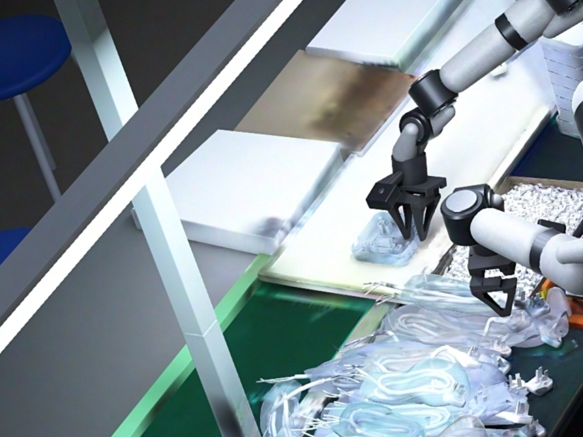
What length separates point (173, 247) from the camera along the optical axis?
372.0cm

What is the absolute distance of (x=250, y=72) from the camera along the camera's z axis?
4.948 metres

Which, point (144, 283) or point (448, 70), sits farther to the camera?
point (144, 283)

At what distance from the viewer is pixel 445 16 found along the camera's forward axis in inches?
192.37

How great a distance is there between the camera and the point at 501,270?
374.6 cm

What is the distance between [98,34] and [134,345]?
946 mm

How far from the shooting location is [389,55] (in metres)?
4.755

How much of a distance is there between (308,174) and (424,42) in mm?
447

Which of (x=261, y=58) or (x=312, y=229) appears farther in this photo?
(x=261, y=58)

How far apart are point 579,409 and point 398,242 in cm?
88.4

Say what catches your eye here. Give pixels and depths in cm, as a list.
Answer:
- bagged white cord (425, 289): 407.7 cm

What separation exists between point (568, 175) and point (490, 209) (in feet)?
2.682

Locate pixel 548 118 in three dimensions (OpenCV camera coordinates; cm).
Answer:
(44.5, -17.3, 451.2)

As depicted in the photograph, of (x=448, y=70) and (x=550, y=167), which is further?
(x=550, y=167)

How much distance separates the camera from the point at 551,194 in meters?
4.336

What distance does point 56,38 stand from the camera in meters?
5.808

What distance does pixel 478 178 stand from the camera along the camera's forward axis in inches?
174.07

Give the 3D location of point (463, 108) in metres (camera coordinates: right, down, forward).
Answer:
(0.303, -0.194, 4.604)
